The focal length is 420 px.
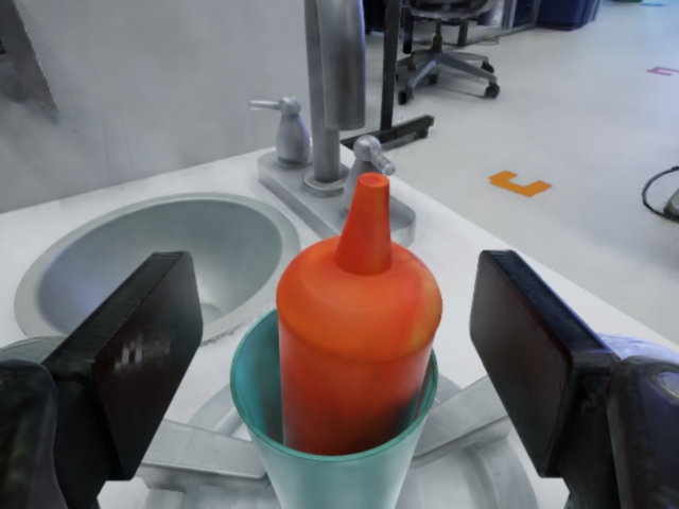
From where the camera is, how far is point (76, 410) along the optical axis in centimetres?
5.2

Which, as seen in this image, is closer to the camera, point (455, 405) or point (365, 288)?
point (365, 288)

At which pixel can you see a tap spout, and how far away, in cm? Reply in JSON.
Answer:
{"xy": [334, 44], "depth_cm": 17.6}

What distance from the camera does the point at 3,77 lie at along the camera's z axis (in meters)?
0.28

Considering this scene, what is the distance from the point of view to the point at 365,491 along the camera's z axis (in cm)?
9.5

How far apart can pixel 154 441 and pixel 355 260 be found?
110mm

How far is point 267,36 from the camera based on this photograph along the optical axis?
0.36 metres

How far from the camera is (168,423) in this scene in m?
0.15

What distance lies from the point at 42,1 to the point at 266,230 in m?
0.20

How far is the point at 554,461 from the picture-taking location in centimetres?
6.0

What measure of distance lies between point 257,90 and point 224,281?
17.3 cm

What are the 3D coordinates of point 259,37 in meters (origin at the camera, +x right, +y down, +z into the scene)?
(-0.067, -0.181, 0.353)

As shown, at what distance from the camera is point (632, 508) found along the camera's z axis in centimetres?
3.5

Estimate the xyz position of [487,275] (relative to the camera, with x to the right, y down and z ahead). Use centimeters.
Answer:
(2.9, 0.4, 8.3)

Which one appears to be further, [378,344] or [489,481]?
[489,481]

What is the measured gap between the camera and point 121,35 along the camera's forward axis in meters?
0.30

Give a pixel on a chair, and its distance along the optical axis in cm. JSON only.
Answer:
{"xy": [406, 97], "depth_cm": 188.6}

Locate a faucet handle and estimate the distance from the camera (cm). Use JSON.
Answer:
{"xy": [290, 105], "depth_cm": 31.2}

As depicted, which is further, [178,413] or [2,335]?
[2,335]

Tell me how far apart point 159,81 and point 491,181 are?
1.16 metres
